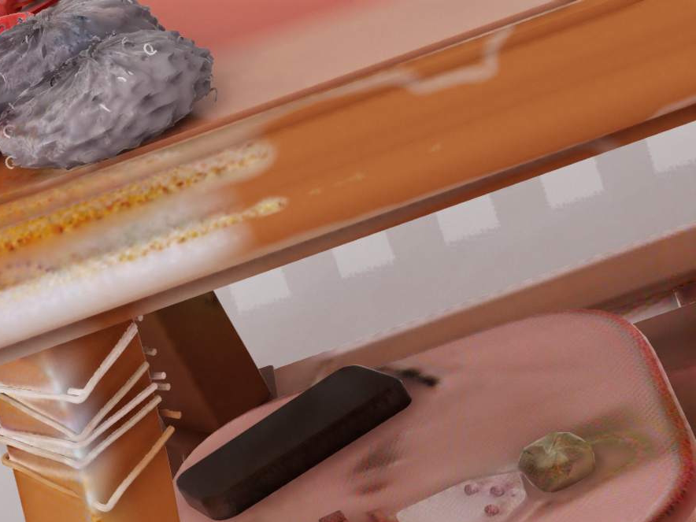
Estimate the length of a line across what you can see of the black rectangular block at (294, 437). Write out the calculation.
True size ≈ 12.5 cm
Endpoints: (189, 505), (392, 375)
Size in pixels = √((392 - 189)² + (505 - 375)²) = 241 px
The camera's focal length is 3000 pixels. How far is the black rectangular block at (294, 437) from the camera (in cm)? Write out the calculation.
Depth = focal length · true size / size in pixels = 3000 · 12.5 / 241 = 155.6 cm
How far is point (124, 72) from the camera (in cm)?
110.2
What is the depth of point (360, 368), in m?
1.524
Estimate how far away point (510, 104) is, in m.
1.108
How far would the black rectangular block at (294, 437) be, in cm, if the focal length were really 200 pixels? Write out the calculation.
Depth = focal length · true size / size in pixels = 200 · 12.5 / 241 = 10.4 cm
